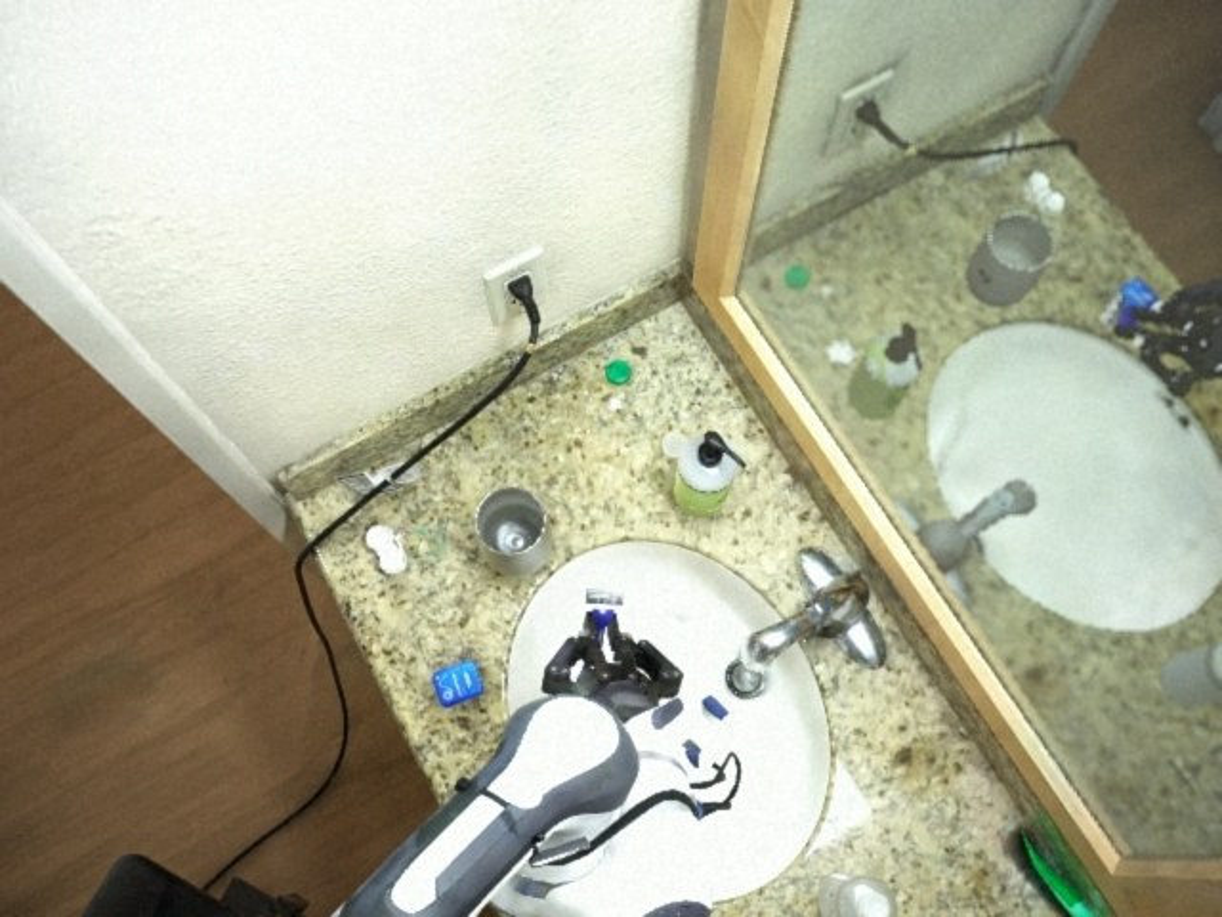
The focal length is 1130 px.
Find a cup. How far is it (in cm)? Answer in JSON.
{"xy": [512, 551], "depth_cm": 132.3}
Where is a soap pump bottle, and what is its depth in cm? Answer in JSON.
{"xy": [695, 490], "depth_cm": 126.3}
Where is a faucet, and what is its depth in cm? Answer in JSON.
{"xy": [841, 602], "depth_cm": 118.1}
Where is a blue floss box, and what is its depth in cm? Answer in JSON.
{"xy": [466, 686], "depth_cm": 127.7}
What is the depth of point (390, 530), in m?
1.352
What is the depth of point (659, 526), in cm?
135.5
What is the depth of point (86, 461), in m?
2.272
